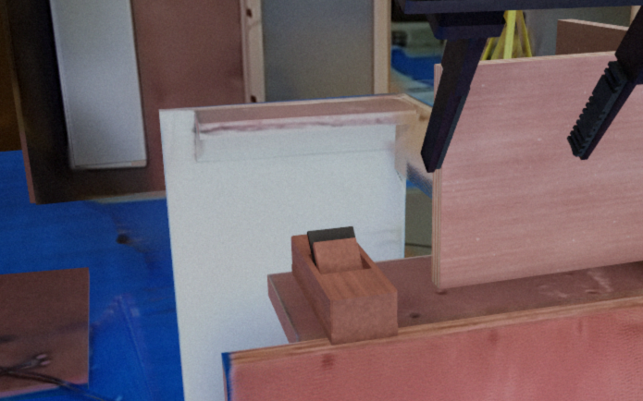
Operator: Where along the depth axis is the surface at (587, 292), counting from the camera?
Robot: 0.491 m
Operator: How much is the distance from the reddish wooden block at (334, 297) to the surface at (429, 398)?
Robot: 0.087 m
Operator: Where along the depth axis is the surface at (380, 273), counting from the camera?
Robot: 0.458 m
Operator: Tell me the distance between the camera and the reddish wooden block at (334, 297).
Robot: 0.427 m
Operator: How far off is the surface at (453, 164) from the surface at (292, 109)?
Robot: 0.619 m
